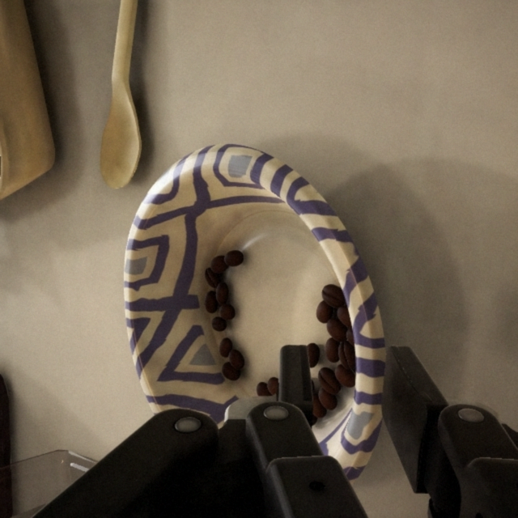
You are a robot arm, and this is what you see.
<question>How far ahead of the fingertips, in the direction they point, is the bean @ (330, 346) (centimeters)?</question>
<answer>7.2 centimeters</answer>
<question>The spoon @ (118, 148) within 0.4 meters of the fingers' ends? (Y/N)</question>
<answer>Y</answer>
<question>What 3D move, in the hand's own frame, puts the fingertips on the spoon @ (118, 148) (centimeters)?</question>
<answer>Left 9.5 centimeters, up 5.1 centimeters and forward 19.0 centimeters</answer>
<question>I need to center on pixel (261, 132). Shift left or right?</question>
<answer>Left</answer>
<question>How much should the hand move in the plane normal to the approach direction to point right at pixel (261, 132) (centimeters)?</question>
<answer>Left 1.7 centimeters and up 6.3 centimeters</answer>
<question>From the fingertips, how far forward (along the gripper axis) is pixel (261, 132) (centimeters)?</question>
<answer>11.4 centimeters</answer>
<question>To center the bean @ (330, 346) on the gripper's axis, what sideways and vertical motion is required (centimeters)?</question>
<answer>Right 0.9 centimeters and down 2.1 centimeters</answer>
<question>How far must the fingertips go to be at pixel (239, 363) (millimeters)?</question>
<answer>124 millimeters</answer>
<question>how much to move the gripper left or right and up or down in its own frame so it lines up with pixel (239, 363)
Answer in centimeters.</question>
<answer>Left 2.8 centimeters and down 4.6 centimeters</answer>
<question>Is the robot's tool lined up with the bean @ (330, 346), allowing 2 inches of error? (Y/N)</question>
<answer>Y</answer>
